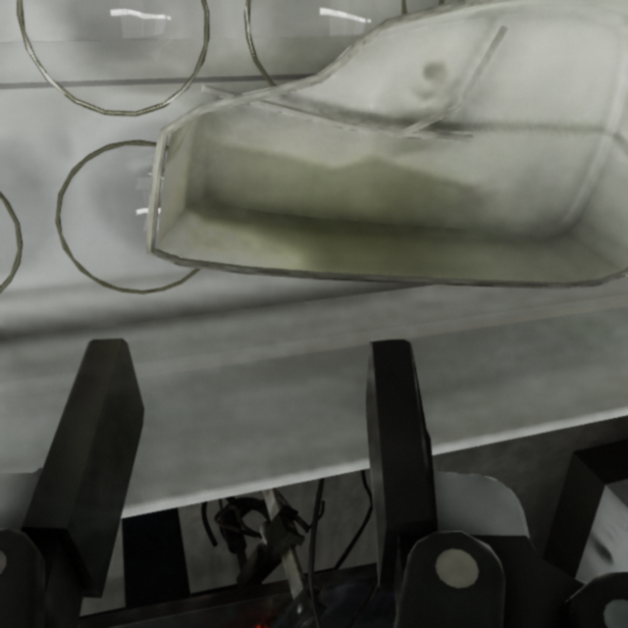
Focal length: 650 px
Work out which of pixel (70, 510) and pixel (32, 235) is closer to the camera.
pixel (70, 510)

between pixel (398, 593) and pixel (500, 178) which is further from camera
pixel (500, 178)

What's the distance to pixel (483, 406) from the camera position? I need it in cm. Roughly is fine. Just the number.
17

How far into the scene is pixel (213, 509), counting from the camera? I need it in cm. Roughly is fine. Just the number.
187

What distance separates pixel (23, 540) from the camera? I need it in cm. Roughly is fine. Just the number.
8

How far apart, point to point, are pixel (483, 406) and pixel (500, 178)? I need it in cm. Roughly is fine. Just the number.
7

